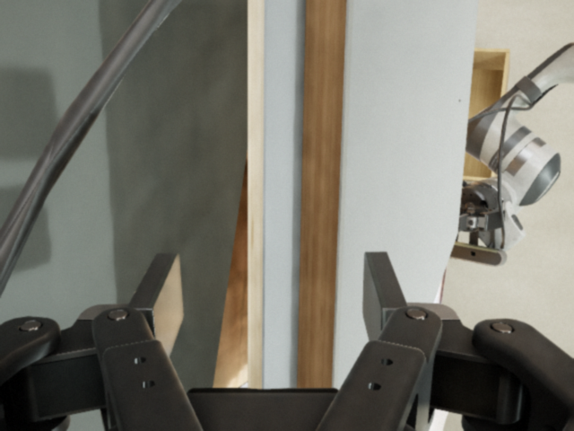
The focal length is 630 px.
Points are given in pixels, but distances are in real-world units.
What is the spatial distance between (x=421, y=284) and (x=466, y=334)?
0.373 meters

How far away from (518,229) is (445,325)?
3.228ft

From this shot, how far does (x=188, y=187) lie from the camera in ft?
0.899

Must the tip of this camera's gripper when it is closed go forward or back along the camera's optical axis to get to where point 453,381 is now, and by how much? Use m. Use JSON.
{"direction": "back", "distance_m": 0.055}

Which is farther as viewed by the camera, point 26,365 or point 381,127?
point 381,127

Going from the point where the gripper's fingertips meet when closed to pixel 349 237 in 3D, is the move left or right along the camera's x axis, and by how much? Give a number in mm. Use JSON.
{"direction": "right", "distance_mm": 30}

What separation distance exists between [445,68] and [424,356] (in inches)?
16.72

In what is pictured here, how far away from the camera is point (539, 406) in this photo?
12.1cm

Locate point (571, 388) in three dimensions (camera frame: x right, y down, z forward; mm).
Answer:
(52, 32, 117)

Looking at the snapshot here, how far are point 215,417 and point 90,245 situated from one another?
0.116 meters

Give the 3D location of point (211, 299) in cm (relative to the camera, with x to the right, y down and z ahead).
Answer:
(-3.7, 4.1, 30.7)

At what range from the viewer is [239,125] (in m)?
0.318

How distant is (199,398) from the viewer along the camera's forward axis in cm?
11.9

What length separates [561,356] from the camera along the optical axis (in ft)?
0.421

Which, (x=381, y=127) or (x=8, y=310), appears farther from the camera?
(x=381, y=127)

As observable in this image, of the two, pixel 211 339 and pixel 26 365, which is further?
pixel 211 339

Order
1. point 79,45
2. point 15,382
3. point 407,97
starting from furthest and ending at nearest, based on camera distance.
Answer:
point 407,97
point 79,45
point 15,382

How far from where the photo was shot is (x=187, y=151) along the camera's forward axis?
270 millimetres

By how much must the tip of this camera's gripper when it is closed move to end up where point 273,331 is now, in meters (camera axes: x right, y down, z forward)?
(0.000, 0.023, 0.040)

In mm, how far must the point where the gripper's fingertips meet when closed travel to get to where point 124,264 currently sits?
67

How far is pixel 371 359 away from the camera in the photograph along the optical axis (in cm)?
12.0

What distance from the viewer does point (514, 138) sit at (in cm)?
111.0

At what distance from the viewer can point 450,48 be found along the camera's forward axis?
53.2 centimetres

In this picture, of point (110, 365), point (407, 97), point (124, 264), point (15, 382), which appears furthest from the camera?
point (407, 97)

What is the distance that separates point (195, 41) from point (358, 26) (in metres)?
0.072

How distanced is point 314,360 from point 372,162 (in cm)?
9.1

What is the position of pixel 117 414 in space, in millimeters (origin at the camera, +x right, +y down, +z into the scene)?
(-28, 33, 105)
